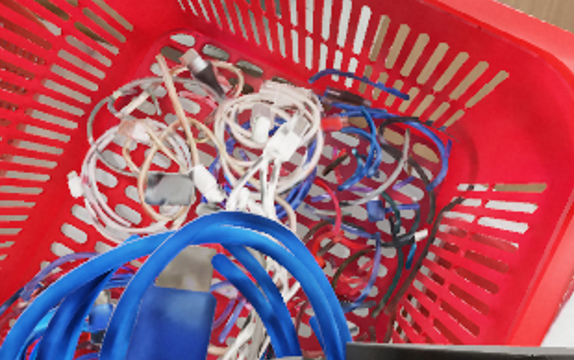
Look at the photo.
At what distance from the camera does the blue coil at pixel column 186, row 314 appear?
Options: 7.9 cm | 17.0 cm
7.9 cm
At what distance from the camera does point column 258, row 193 appear?
Options: 35.5 cm | 24.3 cm
24.3 cm
At what distance from the camera does point column 284, row 205 appear?
Options: 47.0 cm | 24.2 cm
24.2 cm
At what distance from the camera does point column 328, row 99 appear?
Options: 18.0 cm | 37.7 cm | 26.1 cm | 12.5 cm
26.1 cm
At what distance from the camera does point column 549, row 307 appear?
Options: 14.0 cm | 26.3 cm
14.0 cm
At what distance from the camera does point column 217, row 82 appear?
Options: 40.8 cm | 26.6 cm
26.6 cm
Compute the depth of point column 282, row 91 in camera coordinates.
Options: 15.7 cm | 25.1 cm | 9.8 cm
25.1 cm
